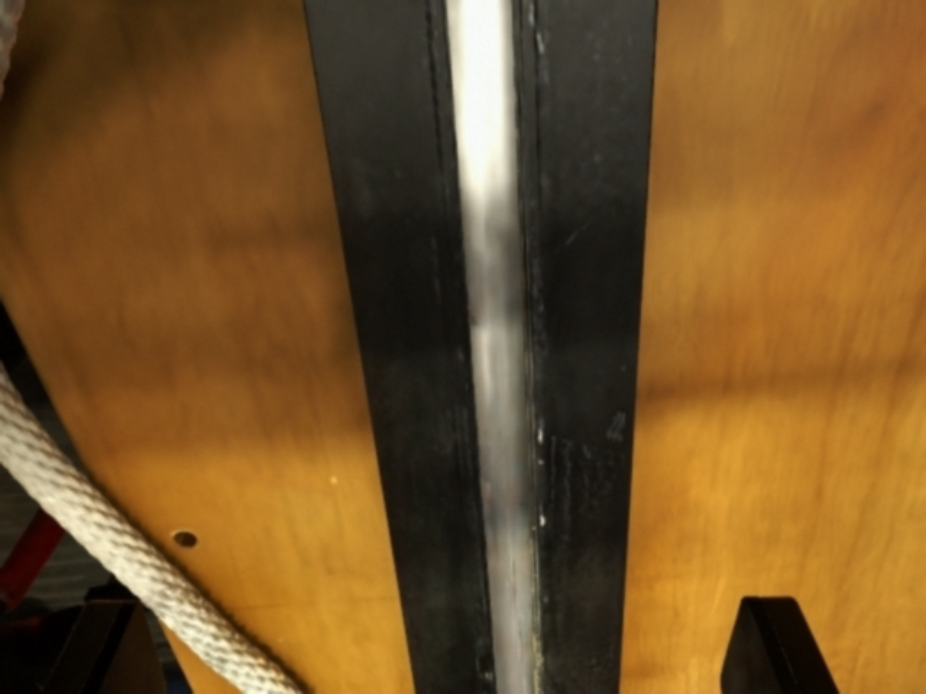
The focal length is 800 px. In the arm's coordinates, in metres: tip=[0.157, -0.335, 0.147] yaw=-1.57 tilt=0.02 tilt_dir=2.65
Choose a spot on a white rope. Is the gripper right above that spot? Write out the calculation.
White rope: at (220, 652)
Going straight down, the gripper lands at: (452, 336)
Offset right in the picture: about -0.095 m
Offset up in the picture: about -0.177 m
Picture right, in the arm's axes = (cos(yaw), sin(yaw)) = (cos(-1.57), sin(-1.57)) = (0.001, -1.000)
Picture up, in the arm's axes = (-sin(yaw), cos(yaw)) = (1.000, 0.001)
Move = offset right * picture right + offset up * picture up = -0.095 * (0.001, -1.000) + (-0.177) * (1.000, 0.001) = (-0.177, 0.095) m
Target = tip + move = (0.157, -0.335) + (-0.177, 0.095) = (-0.020, -0.240) m
Length of the move = sqrt((-0.177)^2 + 0.095^2) = 0.201 m
Lined up (within 0.02 m)? 0.201 >= 0.02, so no
